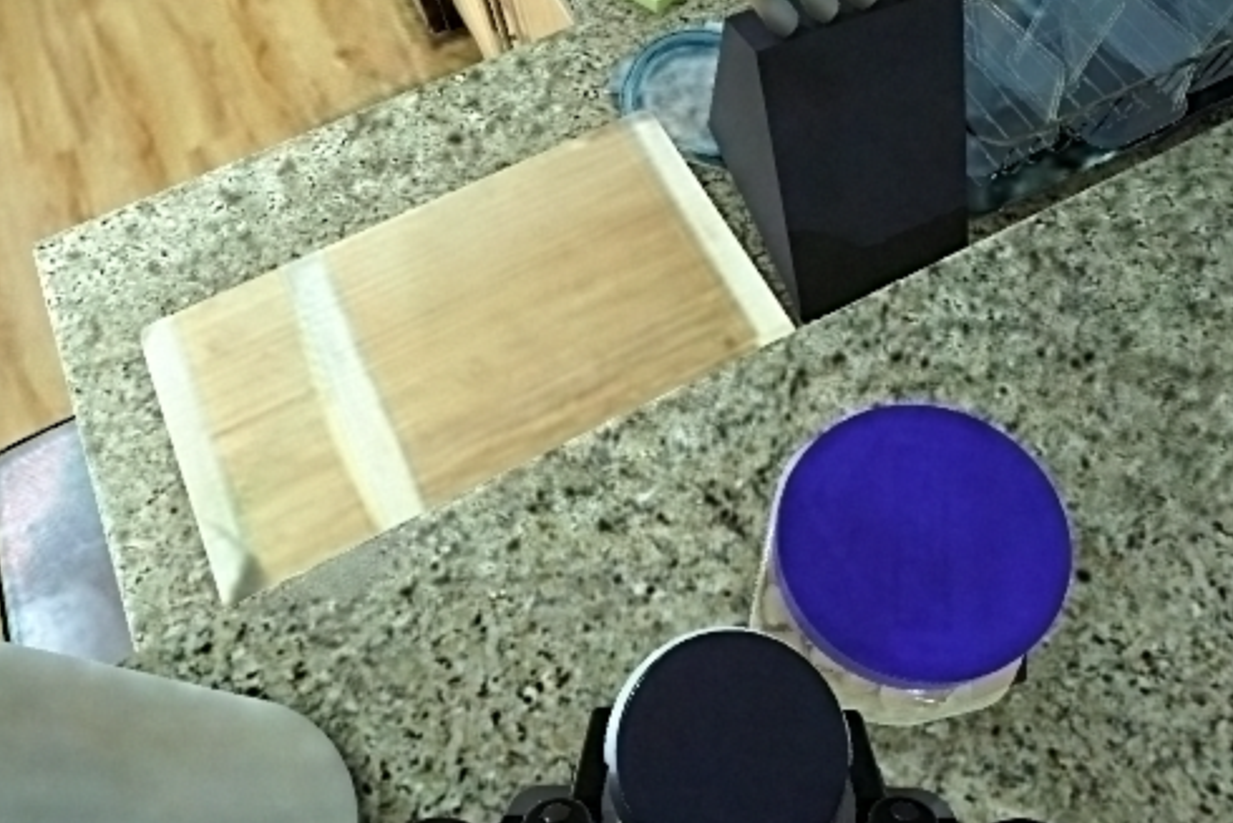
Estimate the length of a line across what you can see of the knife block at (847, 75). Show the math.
Actual span ≈ 19.8 cm
Endpoints: (712, 98), (963, 57)
Span in the image = √((963 − 712)² + (98 − 57)²) = 254 px
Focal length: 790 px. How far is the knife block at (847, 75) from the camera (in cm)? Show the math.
Distance = focal length × actual span / span in the image = 790 × 19.8 / 254 = 61.6 cm
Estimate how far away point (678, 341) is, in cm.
63.3
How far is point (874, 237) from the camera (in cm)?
64.2
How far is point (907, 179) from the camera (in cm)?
62.2
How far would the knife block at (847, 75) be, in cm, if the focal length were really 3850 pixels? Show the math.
Distance = focal length × actual span / span in the image = 3850 × 19.8 / 254 = 300.1 cm
